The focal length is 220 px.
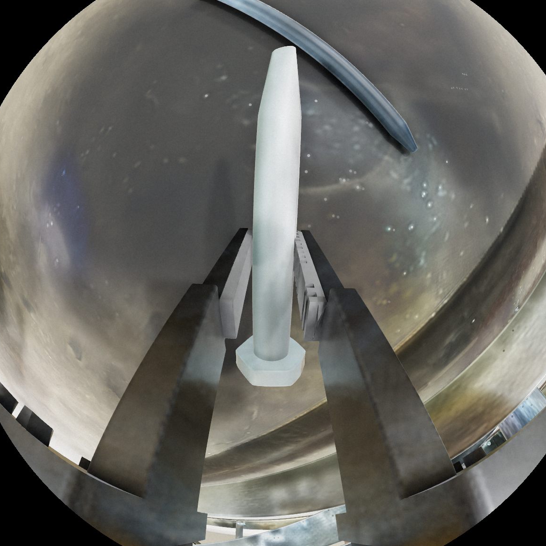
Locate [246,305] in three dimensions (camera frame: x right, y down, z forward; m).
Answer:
(-0.020, 0.025, 0.166)

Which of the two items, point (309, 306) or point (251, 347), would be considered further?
point (251, 347)

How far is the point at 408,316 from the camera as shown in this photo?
0.172 m

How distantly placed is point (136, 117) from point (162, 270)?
11.9 centimetres

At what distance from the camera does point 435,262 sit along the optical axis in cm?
15.3

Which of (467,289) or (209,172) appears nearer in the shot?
(209,172)

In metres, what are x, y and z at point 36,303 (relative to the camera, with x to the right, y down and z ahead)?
(-0.315, 0.045, 0.175)

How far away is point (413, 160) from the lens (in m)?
0.124

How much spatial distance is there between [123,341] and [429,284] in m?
0.293

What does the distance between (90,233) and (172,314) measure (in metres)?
0.181

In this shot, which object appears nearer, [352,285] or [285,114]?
[285,114]

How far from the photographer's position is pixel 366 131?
11.9cm

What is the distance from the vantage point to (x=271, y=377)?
3.65 inches

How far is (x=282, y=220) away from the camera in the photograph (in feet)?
0.260

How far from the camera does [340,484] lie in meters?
0.111

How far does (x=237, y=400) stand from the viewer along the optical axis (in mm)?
210

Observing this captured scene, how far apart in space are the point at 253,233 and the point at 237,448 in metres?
0.330
